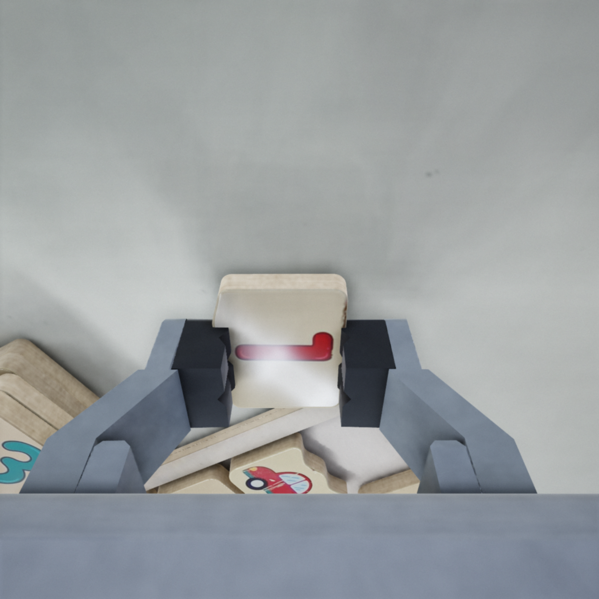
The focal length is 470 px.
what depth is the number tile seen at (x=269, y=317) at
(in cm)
9.8 centimetres.
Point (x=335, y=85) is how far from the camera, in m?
0.090 metres.
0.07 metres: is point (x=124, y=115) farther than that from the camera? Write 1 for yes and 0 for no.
1
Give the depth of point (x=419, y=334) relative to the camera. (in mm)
128 millimetres.
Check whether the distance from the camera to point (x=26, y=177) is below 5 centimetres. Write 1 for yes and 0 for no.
0
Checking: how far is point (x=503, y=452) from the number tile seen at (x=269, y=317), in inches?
1.9 inches.
